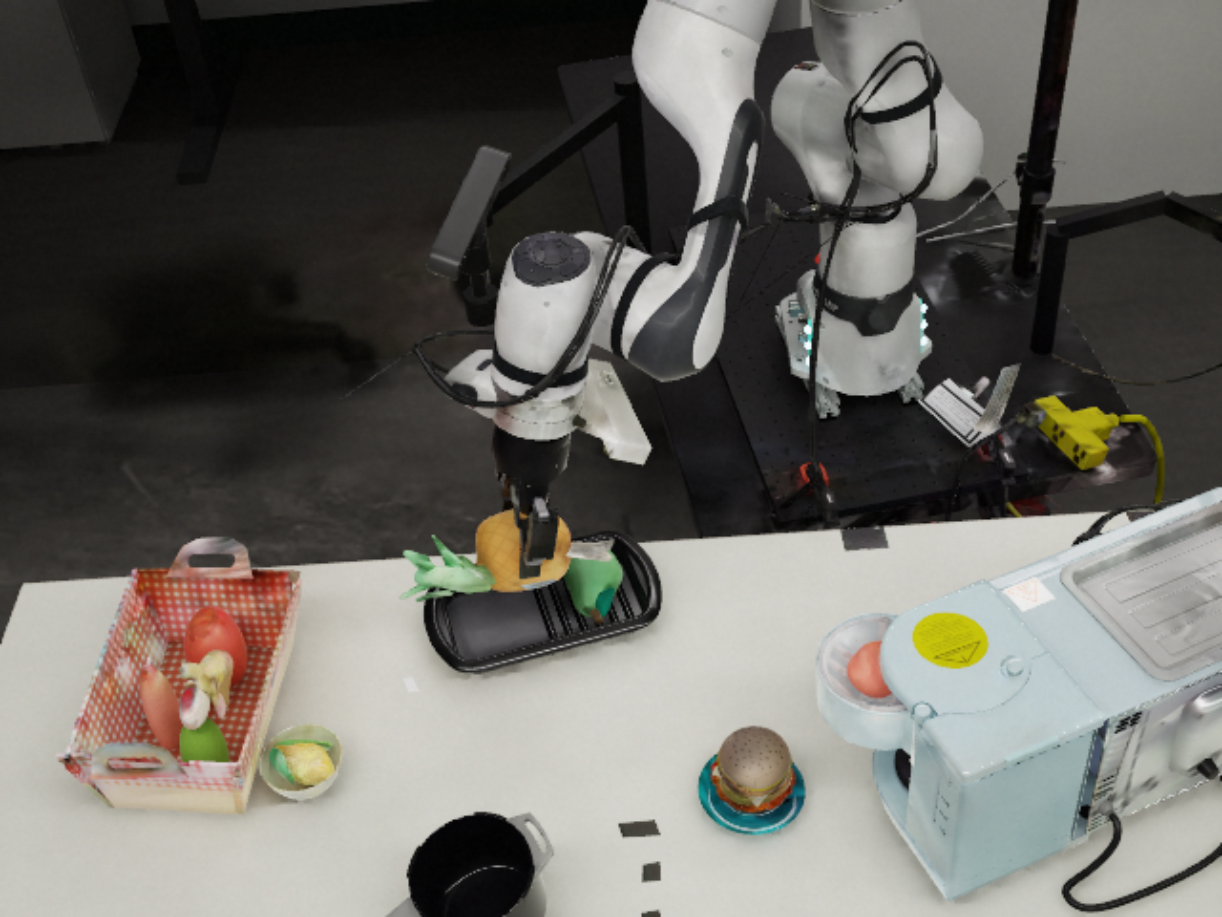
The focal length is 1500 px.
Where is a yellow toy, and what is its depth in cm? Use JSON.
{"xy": [306, 759], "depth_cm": 146.5}
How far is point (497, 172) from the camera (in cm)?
153.3
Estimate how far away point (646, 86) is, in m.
1.342
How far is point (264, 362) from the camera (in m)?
3.269
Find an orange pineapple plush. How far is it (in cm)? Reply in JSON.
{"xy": [489, 541], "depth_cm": 148.4}
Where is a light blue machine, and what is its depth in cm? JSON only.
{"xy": [995, 761], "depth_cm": 121.7}
